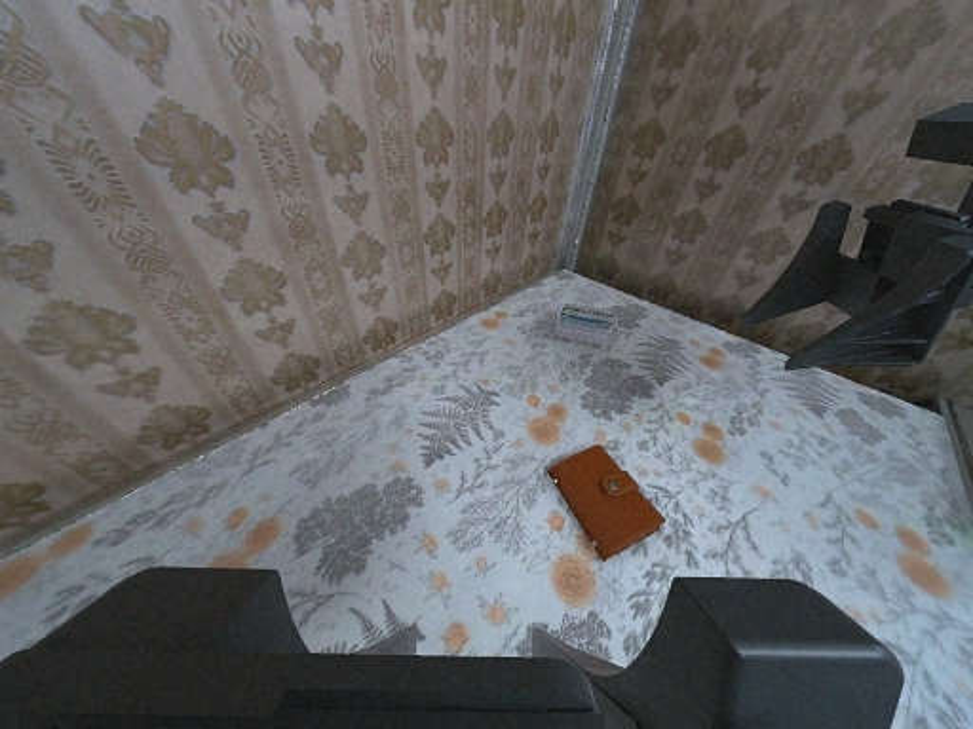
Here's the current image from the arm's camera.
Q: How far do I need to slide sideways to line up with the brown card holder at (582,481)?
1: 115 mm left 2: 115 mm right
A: 2
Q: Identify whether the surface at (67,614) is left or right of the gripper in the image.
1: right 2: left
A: 2
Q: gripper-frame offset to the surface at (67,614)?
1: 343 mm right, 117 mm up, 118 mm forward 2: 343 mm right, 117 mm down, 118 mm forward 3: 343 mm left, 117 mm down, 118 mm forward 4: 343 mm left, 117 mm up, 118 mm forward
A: 3
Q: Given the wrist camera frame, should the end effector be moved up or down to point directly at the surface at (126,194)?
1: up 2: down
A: 1
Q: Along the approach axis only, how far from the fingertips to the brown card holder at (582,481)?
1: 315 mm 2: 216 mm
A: 2
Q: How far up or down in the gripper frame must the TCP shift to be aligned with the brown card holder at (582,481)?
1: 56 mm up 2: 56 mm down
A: 2
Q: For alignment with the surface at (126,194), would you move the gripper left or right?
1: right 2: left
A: 2
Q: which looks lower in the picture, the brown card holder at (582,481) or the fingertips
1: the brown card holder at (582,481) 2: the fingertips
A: 2
